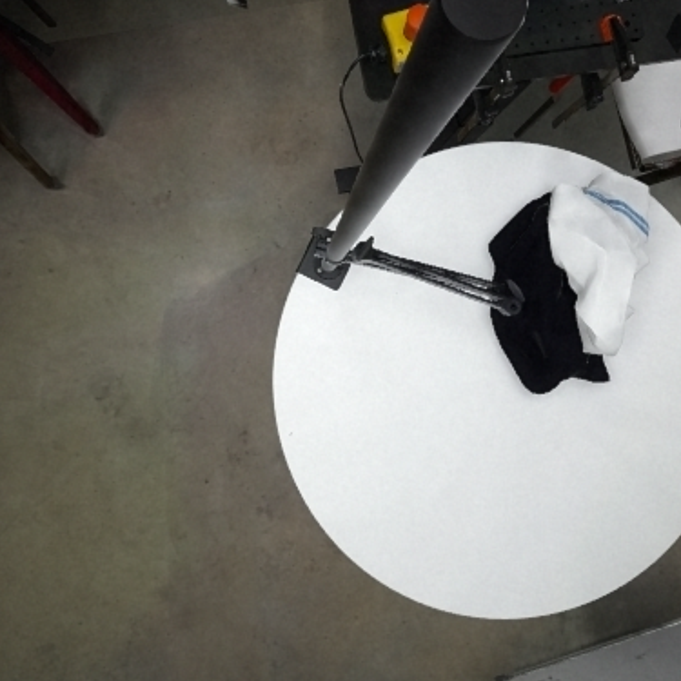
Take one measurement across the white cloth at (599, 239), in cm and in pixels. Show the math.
True size ~ 33.4 cm
Edge pixels: (599, 174), (599, 354)
Size in the image = 354 - 174 = 180 px
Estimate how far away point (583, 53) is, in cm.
80.7
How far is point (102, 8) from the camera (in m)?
1.571
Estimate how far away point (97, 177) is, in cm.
156.1
